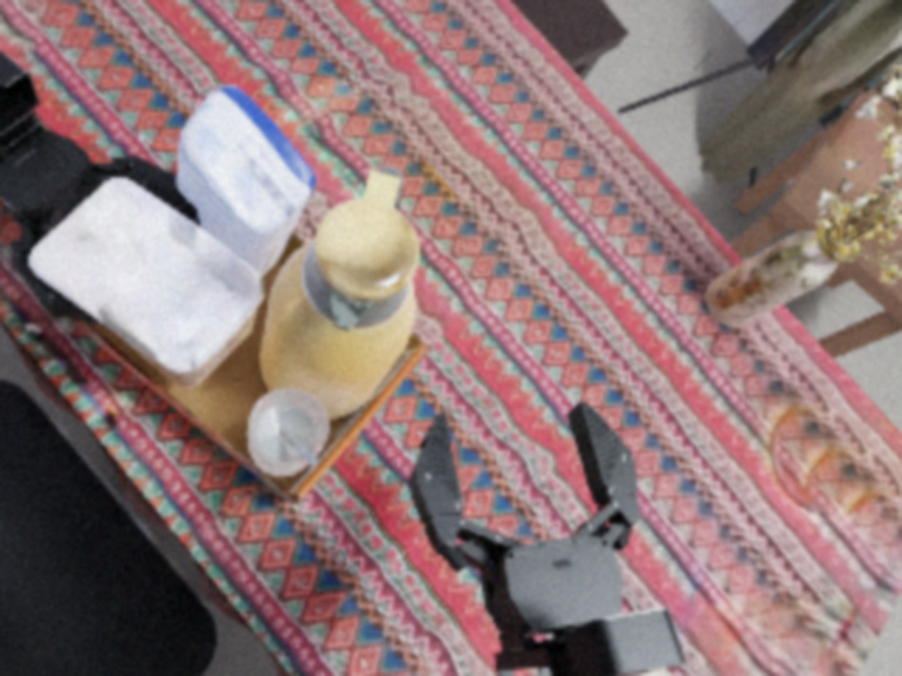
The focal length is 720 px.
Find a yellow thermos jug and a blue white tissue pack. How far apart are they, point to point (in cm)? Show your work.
Yellow thermos jug: at (317, 330), depth ≈ 58.4 cm
Blue white tissue pack: at (235, 136), depth ≈ 60.1 cm
Offset in the image plane ≈ 17.7 cm
Depth offset = 60.1 - 58.4 = 1.7 cm
Distance = √(offset in the image plane² + depth offset²) = √(17.7² + 1.7²) = 17.8 cm
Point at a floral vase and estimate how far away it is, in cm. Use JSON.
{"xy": [793, 260], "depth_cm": 81.2}
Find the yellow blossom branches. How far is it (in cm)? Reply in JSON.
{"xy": [875, 207], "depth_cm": 75.2}
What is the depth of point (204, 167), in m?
0.587
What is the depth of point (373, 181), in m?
0.554
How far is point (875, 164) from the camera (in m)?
1.509
